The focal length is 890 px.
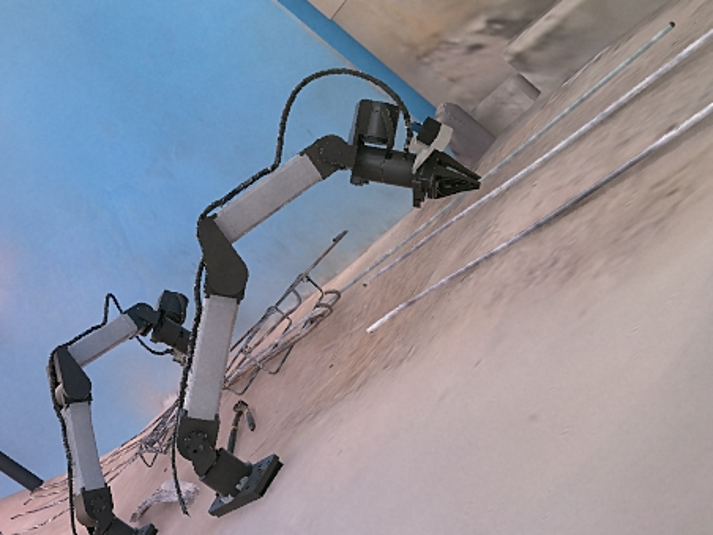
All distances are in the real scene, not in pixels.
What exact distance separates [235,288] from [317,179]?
0.704ft

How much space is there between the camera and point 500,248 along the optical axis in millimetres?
1164

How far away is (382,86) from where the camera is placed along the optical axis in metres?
1.354

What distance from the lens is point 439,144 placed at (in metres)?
1.357

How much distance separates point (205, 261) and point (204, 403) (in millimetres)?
223

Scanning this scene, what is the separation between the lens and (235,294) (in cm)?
139.6

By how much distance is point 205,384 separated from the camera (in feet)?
4.605

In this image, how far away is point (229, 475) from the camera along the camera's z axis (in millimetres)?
1410

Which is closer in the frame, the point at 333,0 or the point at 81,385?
the point at 333,0

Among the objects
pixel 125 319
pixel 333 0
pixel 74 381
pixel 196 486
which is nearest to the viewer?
pixel 333 0

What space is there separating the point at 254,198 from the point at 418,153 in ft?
0.877

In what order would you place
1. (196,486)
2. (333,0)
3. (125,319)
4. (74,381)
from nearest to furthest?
(333,0) → (196,486) → (74,381) → (125,319)

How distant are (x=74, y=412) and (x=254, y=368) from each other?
40.6 cm

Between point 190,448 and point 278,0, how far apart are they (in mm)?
797

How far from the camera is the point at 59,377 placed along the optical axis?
1979 millimetres

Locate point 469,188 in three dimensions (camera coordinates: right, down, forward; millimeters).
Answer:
(181, -126, 1430)

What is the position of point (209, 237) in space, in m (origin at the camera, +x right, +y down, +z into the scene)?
(-0.226, -0.046, 1.372)

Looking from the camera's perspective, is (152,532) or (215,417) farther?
(152,532)

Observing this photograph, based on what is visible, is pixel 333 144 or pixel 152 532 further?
pixel 152 532

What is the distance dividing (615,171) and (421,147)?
16.46 inches

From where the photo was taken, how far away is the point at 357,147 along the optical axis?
1416 mm

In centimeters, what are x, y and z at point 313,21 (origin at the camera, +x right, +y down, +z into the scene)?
(-7.9, -44.9, 162.3)

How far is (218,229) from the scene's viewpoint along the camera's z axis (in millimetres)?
1375
